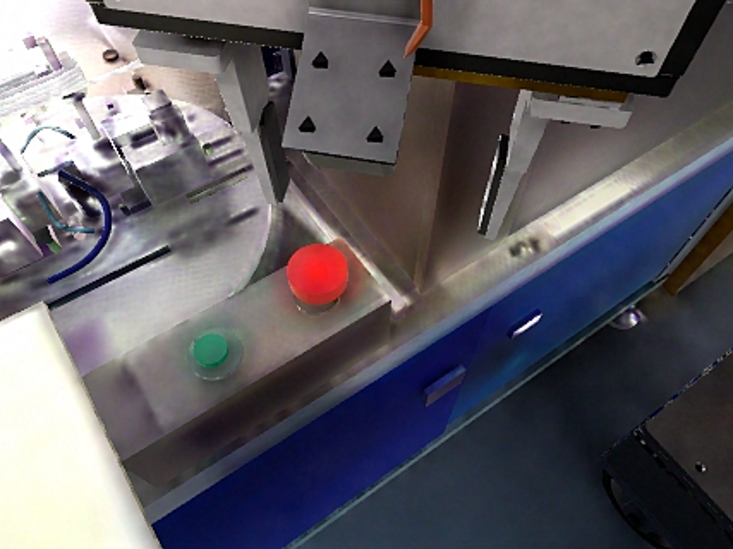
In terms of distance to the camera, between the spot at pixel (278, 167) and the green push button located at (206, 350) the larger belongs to the green push button located at (206, 350).
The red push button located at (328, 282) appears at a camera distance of 13.4 inches.
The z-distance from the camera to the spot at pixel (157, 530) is 16.7 inches.
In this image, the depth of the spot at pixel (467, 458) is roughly 36.5 inches.
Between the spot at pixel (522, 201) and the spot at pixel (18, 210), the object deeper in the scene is the spot at pixel (522, 201).
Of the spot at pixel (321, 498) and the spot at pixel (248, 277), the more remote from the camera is the spot at pixel (321, 498).
